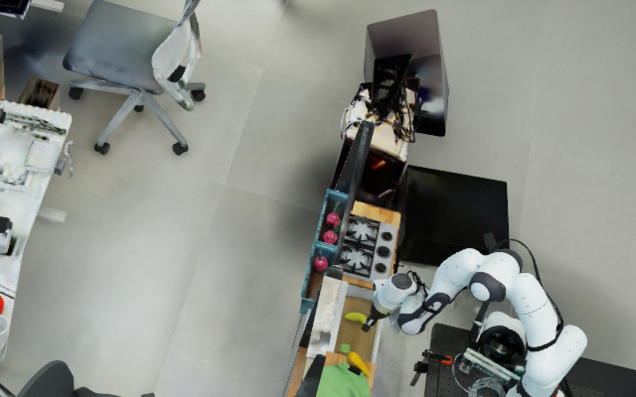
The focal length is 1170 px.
The yellow vegetable at pixel (362, 365) sits 4.22 m from the camera.
In camera coordinates, pixel (615, 205) has a depth of 5.75 m.
From where the picture was taken, the work chair at pixel (145, 51) is about 5.20 m away.
Pixel (605, 316) appears at a camera distance of 5.32 m.
The distance from the camera to pixel (488, 178) comes out to 5.71 m.
The z-distance from the camera to pixel (391, 36) is 5.63 m.
The distance between the lens and pixel (277, 118) is 5.69 m.
Of pixel (516, 172) and pixel (314, 345), the shallower in depth is pixel (314, 345).
